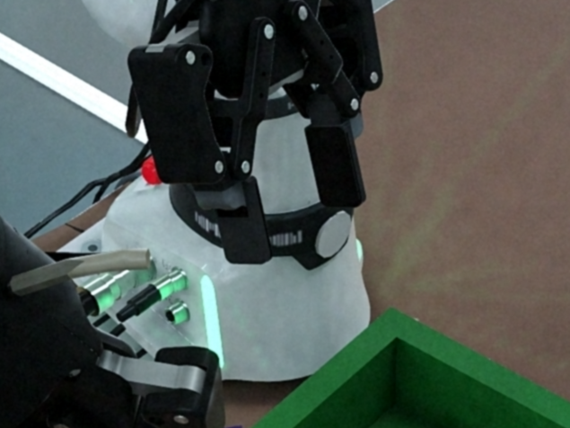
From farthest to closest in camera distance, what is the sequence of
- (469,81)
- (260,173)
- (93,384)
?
(469,81) → (260,173) → (93,384)

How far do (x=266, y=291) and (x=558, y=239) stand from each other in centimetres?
28.4

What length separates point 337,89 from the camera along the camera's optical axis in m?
1.222

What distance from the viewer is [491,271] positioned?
82.20 inches

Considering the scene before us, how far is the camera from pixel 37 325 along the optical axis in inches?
38.06

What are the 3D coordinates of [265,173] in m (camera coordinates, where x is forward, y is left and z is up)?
(1.870, 0.013, 0.026)

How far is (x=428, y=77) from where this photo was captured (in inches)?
89.14

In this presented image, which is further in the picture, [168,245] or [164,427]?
[168,245]

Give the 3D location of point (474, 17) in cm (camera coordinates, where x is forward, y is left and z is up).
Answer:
(232.4, -15.5, 16.1)

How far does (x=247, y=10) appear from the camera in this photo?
3.854ft

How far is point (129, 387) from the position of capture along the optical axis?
3.263 ft

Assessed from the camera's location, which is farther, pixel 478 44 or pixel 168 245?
pixel 478 44

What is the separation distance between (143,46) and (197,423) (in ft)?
0.706

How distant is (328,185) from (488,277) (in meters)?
0.847

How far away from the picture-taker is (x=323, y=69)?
1.211 meters

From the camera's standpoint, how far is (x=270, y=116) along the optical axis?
183.4 cm

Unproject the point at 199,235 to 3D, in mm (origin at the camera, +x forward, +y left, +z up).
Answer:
(1930, 58, -14)

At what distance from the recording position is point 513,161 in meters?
2.183

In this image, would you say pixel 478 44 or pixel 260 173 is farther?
pixel 478 44

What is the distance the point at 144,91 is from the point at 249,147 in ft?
0.175

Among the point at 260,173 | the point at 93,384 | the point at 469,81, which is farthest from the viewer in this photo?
the point at 469,81

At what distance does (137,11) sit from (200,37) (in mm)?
583

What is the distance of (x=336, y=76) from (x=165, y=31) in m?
0.087
